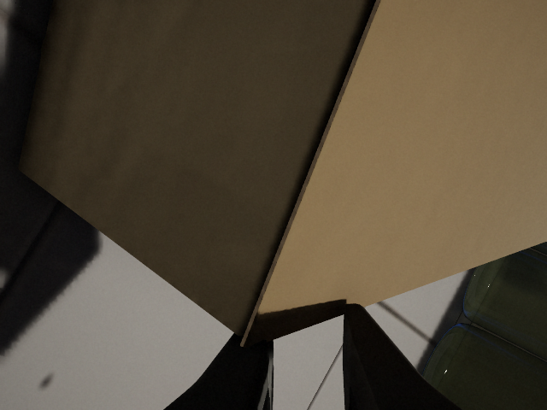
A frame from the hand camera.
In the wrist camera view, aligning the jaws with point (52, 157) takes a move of 0.049m to the left and 0.027m up.
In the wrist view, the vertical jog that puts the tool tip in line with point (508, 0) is 0.055m up.
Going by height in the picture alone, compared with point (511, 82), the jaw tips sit lower.
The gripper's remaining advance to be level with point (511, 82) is 0.037m.
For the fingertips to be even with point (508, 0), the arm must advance 0.023m.
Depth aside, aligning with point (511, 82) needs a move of 0.042m to the right and 0.036m up.
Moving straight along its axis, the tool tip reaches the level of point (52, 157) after 0.016m.
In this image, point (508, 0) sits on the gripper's right.
